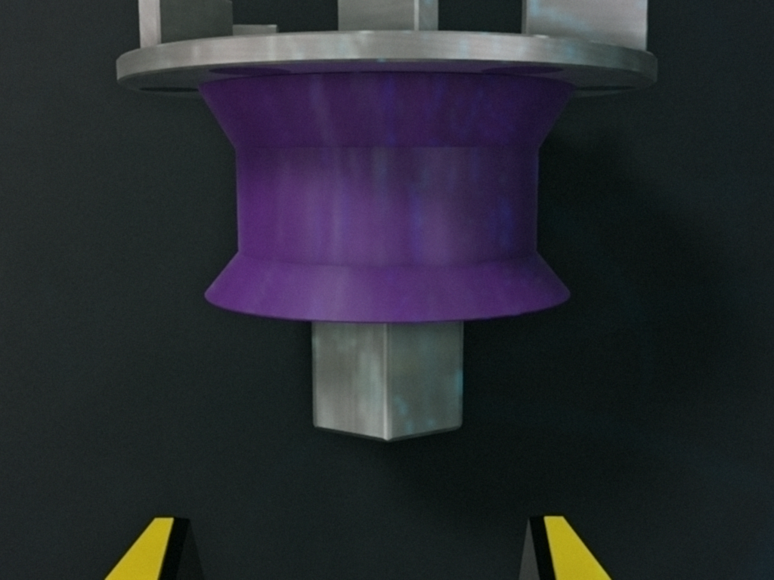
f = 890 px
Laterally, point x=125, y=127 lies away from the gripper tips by 4.4 centimetres to the left.
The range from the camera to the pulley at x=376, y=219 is 10.5 centimetres.
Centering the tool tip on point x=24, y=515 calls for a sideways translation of 5.7 centimetres to the left.
